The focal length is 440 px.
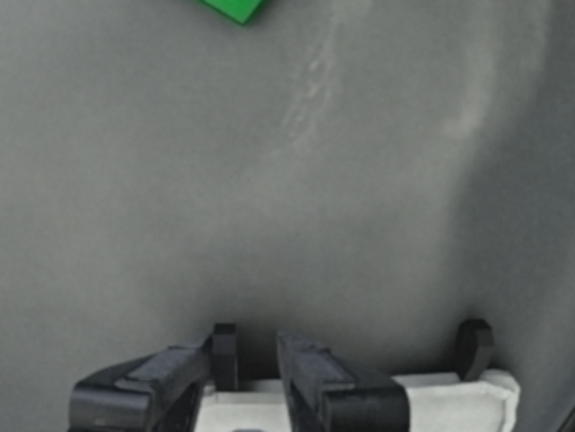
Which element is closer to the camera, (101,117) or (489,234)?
(101,117)

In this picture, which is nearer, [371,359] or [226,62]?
[226,62]

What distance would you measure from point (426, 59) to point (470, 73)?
0.02m

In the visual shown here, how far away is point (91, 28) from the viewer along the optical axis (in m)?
0.13

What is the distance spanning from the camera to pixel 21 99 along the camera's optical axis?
0.14 meters

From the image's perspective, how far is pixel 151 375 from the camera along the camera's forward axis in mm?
98

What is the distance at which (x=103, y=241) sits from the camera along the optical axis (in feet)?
0.50

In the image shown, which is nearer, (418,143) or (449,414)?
(418,143)

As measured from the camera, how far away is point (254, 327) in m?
0.17

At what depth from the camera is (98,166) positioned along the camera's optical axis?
14.6 cm

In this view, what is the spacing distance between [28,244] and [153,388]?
97 mm

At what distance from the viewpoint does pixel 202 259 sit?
15.8 cm

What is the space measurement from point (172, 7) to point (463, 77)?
10.3cm

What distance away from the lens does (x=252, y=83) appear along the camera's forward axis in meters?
0.14

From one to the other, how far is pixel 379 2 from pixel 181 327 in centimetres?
14.1

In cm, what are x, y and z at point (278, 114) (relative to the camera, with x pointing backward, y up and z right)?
(-14.6, 3.4, -0.3)

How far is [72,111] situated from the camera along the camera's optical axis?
0.14 m

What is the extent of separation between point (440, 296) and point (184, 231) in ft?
0.34

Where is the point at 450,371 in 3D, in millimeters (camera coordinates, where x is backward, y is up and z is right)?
(-178, -66, 74)

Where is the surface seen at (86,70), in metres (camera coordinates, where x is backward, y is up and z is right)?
(-0.137, 0.053, -0.068)

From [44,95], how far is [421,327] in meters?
0.17
